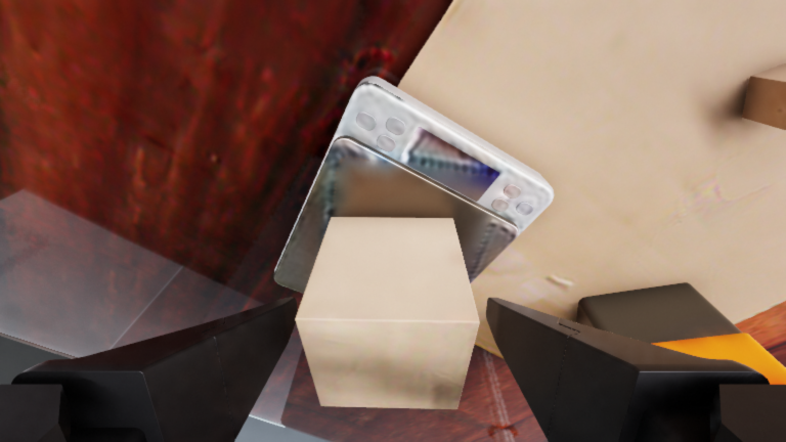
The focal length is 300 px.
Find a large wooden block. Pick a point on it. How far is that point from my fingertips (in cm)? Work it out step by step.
Where the fingertips would meet: pixel (391, 305), depth ≈ 13.5 cm
Large wooden block: pixel (381, 344), depth ≈ 10.2 cm
Forward = object depth - fingertip depth = 10.2 - 13.5 = -3.3 cm
Right of the fingertips ≈ -0.4 cm
Down from the fingertips ≈ 0.4 cm
Distance = sqrt(forward^2 + right^2 + down^2) = sqrt((-3.3)^2 + (-0.4)^2 + 0.4^2) = 3.3 cm
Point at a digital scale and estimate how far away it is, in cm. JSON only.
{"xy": [429, 160], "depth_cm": 13.0}
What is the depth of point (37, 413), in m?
0.050
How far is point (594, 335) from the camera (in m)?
0.081
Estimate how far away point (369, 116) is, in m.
0.120
